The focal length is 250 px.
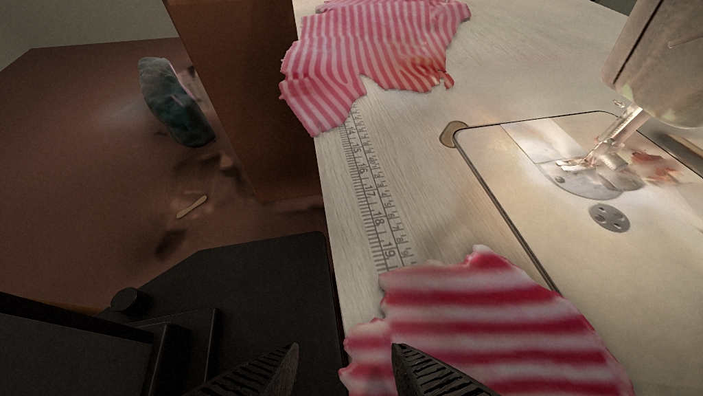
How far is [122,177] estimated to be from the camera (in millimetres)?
1200

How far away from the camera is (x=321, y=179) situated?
0.204 m

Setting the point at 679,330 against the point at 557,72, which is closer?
the point at 679,330

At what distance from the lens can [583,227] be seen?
0.176 meters

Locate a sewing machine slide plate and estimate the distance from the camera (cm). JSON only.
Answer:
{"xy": [542, 147], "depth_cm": 22.6}

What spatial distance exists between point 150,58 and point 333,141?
1.701 m

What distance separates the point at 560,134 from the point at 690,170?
0.097m

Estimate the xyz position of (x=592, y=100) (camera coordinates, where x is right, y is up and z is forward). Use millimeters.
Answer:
(261, 105, 271)

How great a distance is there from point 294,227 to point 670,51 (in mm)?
1005

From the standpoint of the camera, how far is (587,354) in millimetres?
127

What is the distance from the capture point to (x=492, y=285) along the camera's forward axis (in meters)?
0.147

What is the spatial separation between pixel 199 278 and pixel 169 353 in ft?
0.634

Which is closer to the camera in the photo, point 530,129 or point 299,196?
point 530,129

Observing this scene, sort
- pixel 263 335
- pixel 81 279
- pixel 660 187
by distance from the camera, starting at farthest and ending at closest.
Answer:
pixel 81 279, pixel 263 335, pixel 660 187

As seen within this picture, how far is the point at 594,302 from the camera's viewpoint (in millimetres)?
146

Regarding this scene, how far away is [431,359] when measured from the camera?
0.304 ft

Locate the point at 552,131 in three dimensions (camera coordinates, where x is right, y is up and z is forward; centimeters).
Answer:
(19.3, 6.3, 23.9)

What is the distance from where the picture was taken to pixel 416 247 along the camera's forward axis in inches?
6.59
